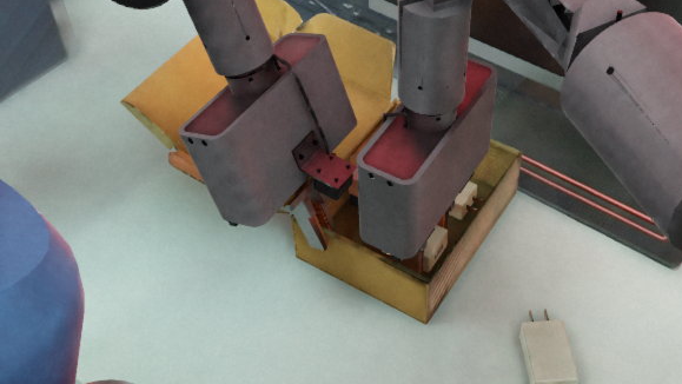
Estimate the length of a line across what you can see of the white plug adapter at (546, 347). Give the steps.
Physical size ~ 3.6 cm
Edges: (524, 353), (568, 343)
Size in pixels = sqrt((568 - 524)**2 + (353 - 343)**2) = 45 px
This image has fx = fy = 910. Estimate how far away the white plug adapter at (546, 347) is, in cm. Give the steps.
Distance = focal length * physical size / size in pixels = 910 * 3.6 / 45 = 72.8 cm
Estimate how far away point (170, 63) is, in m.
0.837
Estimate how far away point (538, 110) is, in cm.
92.3
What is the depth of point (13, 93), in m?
0.955
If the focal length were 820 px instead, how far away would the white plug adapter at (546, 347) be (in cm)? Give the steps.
Distance = focal length * physical size / size in pixels = 820 * 3.6 / 45 = 65.6 cm
